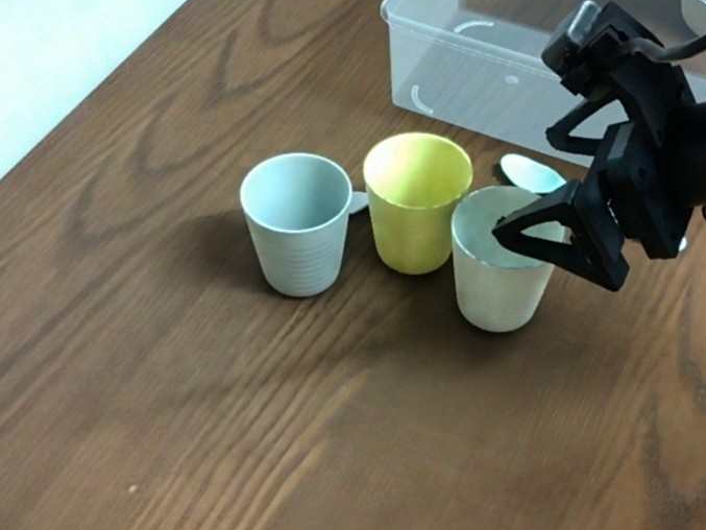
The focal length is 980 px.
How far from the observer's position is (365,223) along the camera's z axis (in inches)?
30.21

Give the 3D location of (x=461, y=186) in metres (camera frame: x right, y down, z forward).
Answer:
(0.079, -0.057, 0.707)

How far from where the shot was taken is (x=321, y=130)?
839 millimetres

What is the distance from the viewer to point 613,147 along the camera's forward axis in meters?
0.526

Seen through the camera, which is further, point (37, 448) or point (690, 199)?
point (37, 448)

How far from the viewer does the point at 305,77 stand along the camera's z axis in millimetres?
886

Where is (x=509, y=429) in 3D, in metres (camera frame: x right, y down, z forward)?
(0.104, 0.109, 0.644)

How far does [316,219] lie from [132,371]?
0.174 m

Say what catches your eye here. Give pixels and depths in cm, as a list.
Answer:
- yellow cup (416, 214): 66.4 cm
- blue-grey cup (290, 192): 71.6 cm

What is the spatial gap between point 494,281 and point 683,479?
17.4 cm

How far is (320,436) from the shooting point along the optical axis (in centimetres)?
64.2

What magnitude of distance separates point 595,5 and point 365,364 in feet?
0.936

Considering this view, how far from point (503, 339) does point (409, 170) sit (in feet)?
0.473

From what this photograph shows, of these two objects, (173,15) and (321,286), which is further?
(173,15)

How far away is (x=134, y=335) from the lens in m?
0.698

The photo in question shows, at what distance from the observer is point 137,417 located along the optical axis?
65.3 cm

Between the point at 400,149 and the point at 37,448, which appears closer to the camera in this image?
the point at 37,448

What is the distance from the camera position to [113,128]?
84.3 centimetres
